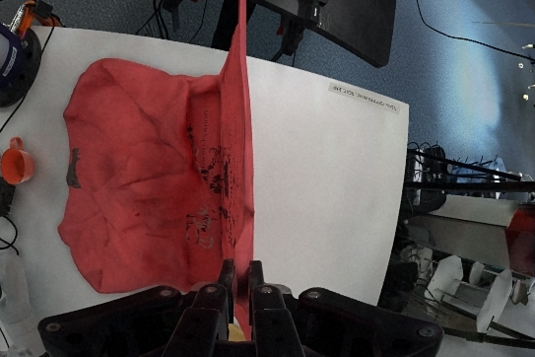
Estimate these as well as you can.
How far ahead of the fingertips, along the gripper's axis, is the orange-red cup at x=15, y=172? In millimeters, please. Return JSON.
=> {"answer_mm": 189}
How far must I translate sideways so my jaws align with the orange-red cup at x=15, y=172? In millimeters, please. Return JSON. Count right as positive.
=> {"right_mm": -395}
